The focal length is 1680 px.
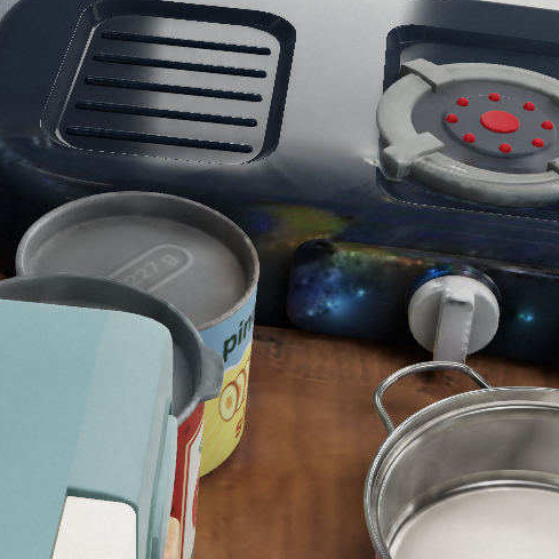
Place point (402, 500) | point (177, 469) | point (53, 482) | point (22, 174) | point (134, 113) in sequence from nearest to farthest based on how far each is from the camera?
1. point (53, 482)
2. point (177, 469)
3. point (402, 500)
4. point (22, 174)
5. point (134, 113)

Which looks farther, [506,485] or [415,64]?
[415,64]

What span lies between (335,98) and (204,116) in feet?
0.148

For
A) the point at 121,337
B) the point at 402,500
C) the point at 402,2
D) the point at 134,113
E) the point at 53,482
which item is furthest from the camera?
the point at 402,2

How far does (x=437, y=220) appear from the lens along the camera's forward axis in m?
0.507

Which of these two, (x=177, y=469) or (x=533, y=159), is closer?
(x=177, y=469)

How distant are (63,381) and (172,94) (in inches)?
11.79

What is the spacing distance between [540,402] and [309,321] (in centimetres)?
8.5

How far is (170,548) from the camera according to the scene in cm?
31.4

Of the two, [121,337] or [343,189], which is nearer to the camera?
[121,337]

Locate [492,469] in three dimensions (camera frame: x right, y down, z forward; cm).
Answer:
(6.0, 5.4, 47.8)

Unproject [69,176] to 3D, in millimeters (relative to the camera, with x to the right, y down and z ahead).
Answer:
(-64, -31, 509)

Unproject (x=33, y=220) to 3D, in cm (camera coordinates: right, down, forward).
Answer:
(-7.6, -1.8, 51.7)

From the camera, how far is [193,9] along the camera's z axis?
0.603 meters

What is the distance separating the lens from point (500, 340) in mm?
518

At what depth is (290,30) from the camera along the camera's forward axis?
23.42 inches

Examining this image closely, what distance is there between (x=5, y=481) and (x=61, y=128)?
0.977 ft

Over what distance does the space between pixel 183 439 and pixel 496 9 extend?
0.977 ft

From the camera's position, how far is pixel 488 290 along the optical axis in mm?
502

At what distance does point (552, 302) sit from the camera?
1.666ft

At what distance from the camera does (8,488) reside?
25.0 cm

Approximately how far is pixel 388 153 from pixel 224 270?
0.086 m

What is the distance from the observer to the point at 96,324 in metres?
0.285
